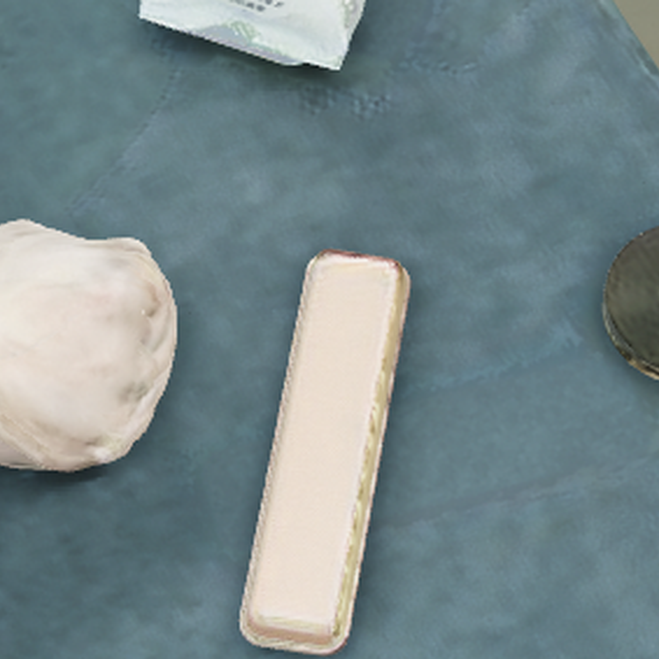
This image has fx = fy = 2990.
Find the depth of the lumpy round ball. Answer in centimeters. 138
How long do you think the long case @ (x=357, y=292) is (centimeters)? 20
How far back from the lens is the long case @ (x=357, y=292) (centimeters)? 146
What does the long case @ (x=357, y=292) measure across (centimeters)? 5
